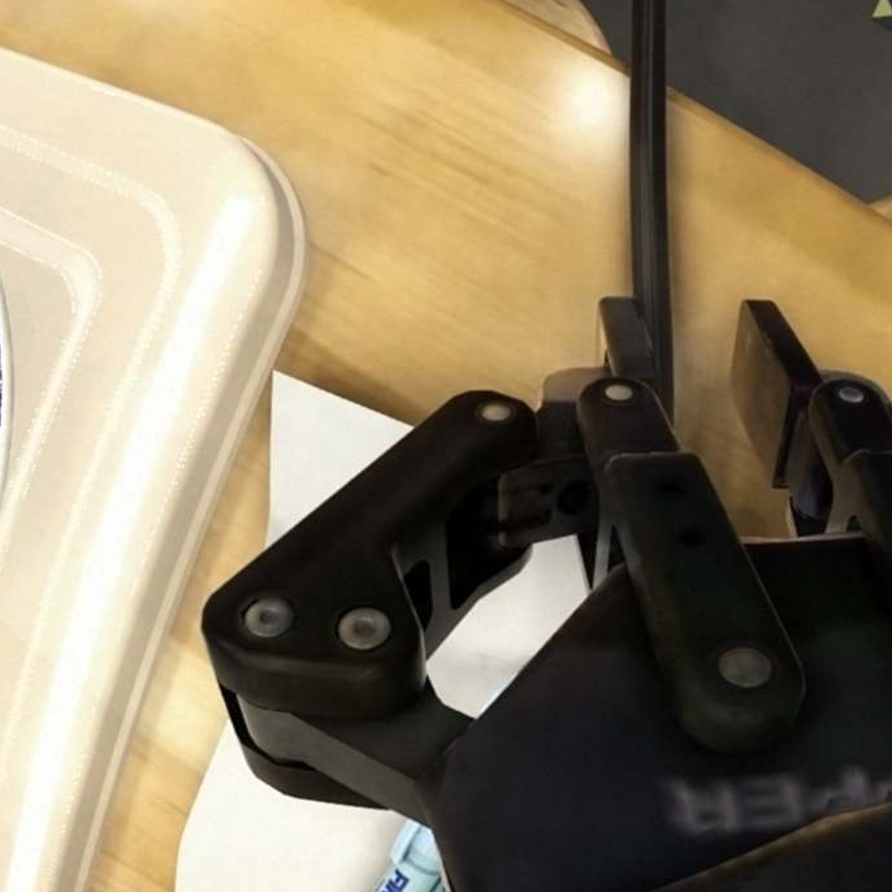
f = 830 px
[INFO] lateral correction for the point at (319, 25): left
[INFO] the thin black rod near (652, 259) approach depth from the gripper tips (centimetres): 2.2
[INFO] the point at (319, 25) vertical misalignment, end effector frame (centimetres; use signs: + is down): -5.9
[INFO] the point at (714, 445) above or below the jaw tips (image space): below
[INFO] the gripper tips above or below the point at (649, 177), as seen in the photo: below
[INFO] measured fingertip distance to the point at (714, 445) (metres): 0.032
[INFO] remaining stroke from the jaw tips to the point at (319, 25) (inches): 2.6
